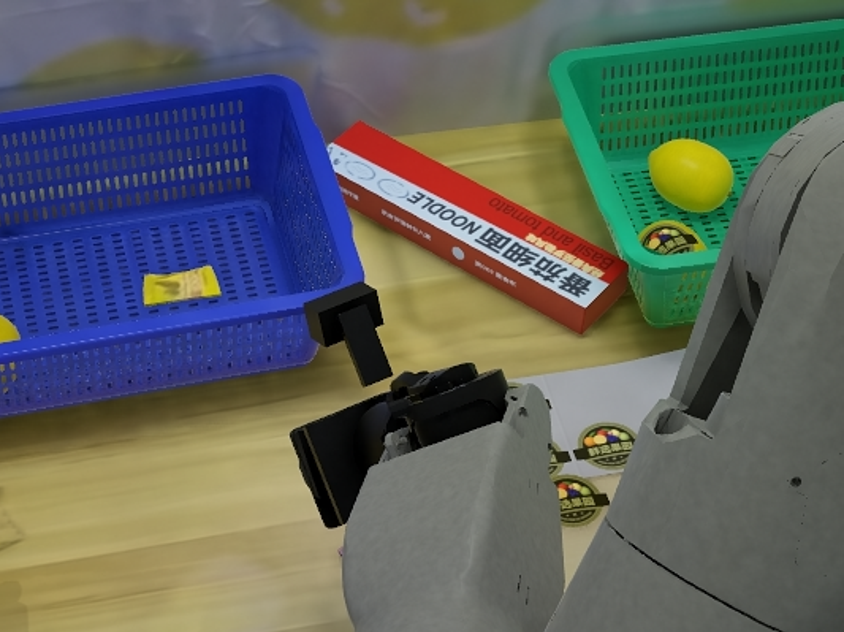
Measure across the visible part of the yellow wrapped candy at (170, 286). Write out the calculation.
Actual span ≈ 6.0 cm
Edge pixels: (142, 291), (216, 280)
Apparent span = √((216 − 142)² + (291 − 280)²) = 75 px
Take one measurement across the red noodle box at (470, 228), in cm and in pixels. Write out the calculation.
Actual span ≈ 7.2 cm
Edge pixels: (451, 264), (491, 190)
Apparent span = √((491 − 451)² + (264 − 190)²) = 84 px
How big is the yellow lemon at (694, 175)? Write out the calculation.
Actual span ≈ 6.8 cm
Edge pixels: (649, 175), (732, 175)
Apparent span = 732 − 649 = 83 px
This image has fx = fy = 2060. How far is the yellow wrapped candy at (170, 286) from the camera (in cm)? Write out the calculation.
Distance = focal length × actual span ÷ apparent span = 2060 × 6.0 ÷ 75 = 164.8 cm
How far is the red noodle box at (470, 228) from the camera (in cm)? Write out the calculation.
Distance = focal length × actual span ÷ apparent span = 2060 × 7.2 ÷ 84 = 176.6 cm
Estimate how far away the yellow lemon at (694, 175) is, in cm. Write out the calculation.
Distance = focal length × actual span ÷ apparent span = 2060 × 6.8 ÷ 83 = 168.8 cm
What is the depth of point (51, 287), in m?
1.651
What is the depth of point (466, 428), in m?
1.151
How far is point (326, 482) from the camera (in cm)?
127.4
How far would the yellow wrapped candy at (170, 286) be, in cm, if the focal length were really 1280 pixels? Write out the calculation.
Distance = focal length × actual span ÷ apparent span = 1280 × 6.0 ÷ 75 = 102.4 cm
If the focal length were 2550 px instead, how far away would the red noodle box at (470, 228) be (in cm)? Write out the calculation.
Distance = focal length × actual span ÷ apparent span = 2550 × 7.2 ÷ 84 = 218.6 cm
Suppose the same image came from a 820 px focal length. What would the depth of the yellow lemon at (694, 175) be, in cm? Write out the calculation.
Distance = focal length × actual span ÷ apparent span = 820 × 6.8 ÷ 83 = 67.2 cm
